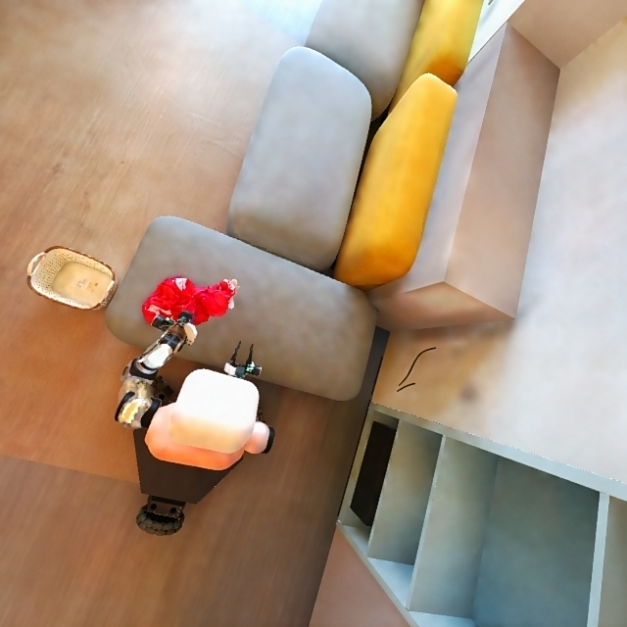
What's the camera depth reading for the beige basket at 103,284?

146.3cm.

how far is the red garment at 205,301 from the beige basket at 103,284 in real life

80.5cm.

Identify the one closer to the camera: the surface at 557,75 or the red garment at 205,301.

The red garment at 205,301.

